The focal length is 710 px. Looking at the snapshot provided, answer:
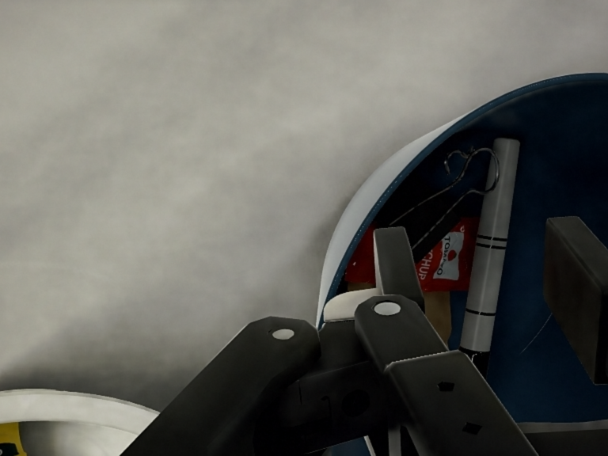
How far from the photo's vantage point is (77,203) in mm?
233

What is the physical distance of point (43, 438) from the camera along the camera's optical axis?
25.2 cm

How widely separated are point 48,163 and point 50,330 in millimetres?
58

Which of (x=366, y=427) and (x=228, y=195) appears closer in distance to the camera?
(x=366, y=427)

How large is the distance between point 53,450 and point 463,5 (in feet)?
0.716

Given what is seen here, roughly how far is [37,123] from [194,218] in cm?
5.9

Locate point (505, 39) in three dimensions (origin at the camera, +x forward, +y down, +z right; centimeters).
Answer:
(27.0, -7.2, 7.7)

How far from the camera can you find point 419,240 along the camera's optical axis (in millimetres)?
268

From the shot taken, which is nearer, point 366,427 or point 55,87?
point 366,427

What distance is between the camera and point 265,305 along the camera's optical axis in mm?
270

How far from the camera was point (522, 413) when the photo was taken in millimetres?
304

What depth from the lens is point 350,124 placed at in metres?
0.258

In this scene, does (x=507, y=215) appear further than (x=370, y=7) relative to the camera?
Yes

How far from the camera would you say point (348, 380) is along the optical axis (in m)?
0.120

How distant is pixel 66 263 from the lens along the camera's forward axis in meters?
0.238

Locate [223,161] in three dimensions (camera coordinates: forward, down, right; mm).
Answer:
(246, -23, -28)

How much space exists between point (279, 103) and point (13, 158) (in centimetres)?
8.7
